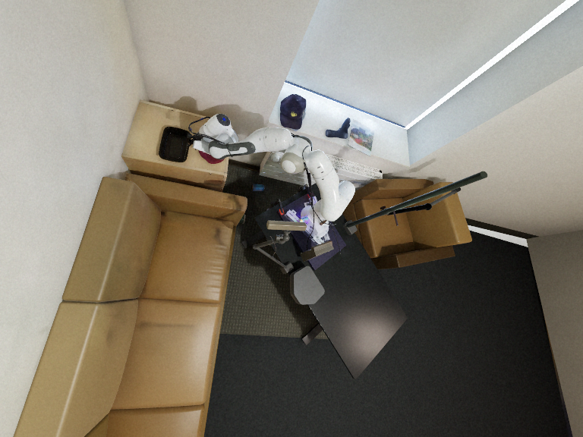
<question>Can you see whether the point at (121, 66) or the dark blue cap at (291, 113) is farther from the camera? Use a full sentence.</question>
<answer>In terms of distance to the camera, between the point at (121, 66) and the dark blue cap at (291, 113) the larger belongs to the dark blue cap at (291, 113).</answer>
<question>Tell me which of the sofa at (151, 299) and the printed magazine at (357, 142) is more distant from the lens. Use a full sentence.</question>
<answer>Seen from the camera, of the sofa at (151, 299) and the printed magazine at (357, 142) the further one is the printed magazine.</answer>
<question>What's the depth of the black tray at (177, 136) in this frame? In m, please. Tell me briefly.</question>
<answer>The camera depth at the black tray at (177, 136) is 1.46m.</answer>
